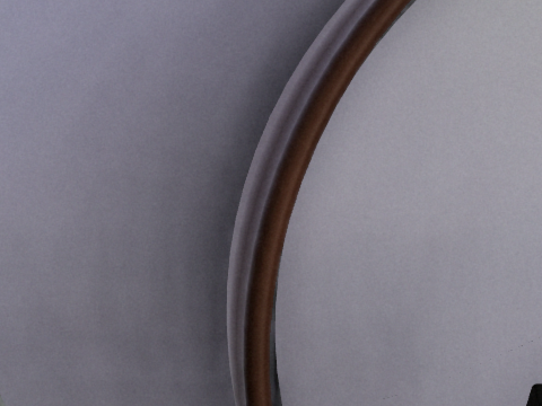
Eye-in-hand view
Question: am i right that the brown headband at <306, 106> is further from camera than the spot at <176, 159>
Answer: No.

Question: How far is it from the spot at <26, 155> over to the brown headband at <306, 106>?
Answer: 5.5 cm.

Question: Tell me the distance from the camera to the spot at <246, 321>.
Answer: 11.2 cm.

Question: Give the 3D distance separating the spot at <176, 159> and the spot at <216, 58>.
Answer: 1.6 cm.

Question: Say the depth of the spot at <26, 155>.
Answer: 14.9 cm.

Question: Need depth of the spot at <517, 284> from the camera.
Answer: 15.3 cm.

